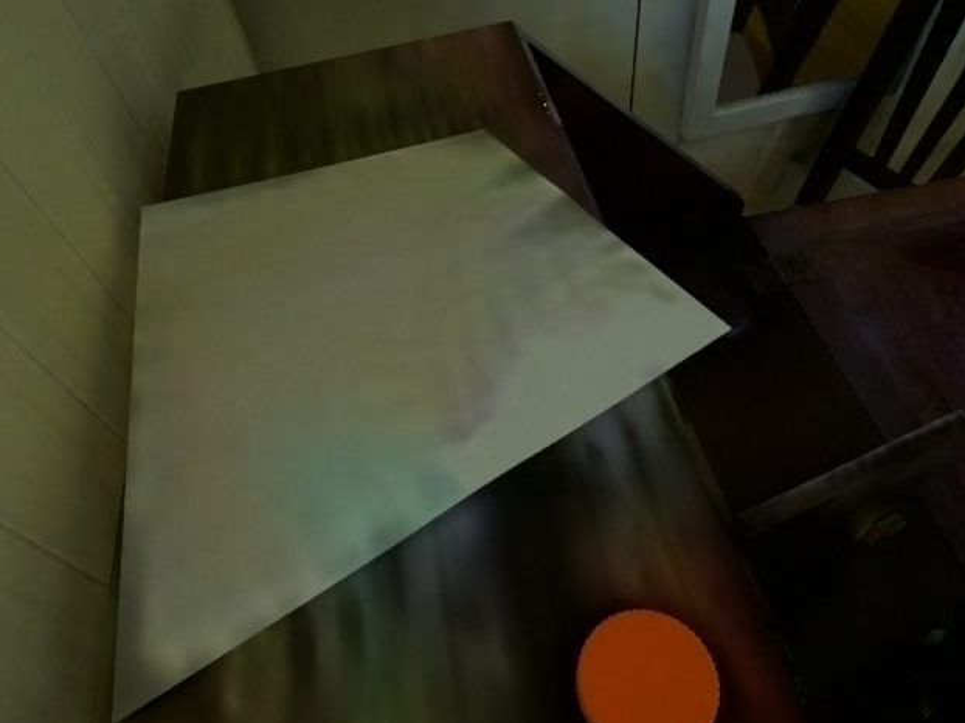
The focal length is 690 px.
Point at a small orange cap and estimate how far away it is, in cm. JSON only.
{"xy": [655, 683], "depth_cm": 24.6}
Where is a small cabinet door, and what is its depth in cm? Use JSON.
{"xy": [782, 537], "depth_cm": 34.3}
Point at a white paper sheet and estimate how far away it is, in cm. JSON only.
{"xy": [298, 301], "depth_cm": 39.2}
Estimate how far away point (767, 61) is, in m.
1.107
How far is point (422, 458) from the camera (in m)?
0.324
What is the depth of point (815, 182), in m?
1.184
